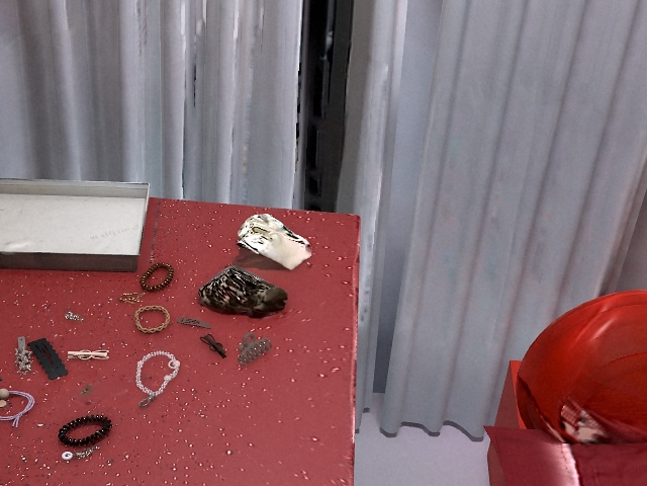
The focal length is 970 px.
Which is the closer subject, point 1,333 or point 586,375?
point 1,333

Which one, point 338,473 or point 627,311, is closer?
point 338,473

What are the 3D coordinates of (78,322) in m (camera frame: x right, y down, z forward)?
(-0.356, 0.115, 1.408)

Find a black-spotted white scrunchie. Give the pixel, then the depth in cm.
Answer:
[269,243], 154.1 cm

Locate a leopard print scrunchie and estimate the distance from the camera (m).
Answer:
(222, 292), 1.432 m

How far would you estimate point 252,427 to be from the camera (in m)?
1.262

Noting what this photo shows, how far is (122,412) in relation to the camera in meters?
1.268

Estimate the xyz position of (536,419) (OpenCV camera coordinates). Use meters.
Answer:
(0.369, 0.306, 1.676)

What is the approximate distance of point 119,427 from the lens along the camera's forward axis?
1.246 m

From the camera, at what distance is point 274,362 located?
136.7 cm

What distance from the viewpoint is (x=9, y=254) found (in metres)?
1.483

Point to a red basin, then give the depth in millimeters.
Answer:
[580, 375], 1575 millimeters

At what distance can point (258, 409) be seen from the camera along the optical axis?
50.78 inches

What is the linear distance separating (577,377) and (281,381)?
53.1 centimetres

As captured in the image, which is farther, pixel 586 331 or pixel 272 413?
pixel 586 331

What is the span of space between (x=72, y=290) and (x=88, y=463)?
0.350m

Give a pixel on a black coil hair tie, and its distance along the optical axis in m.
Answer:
(62, 433), 1.219 m

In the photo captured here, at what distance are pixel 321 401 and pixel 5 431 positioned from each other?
1.342 feet

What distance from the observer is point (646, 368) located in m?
1.554

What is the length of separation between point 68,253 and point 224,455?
453 millimetres

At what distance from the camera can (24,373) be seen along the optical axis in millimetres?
1315
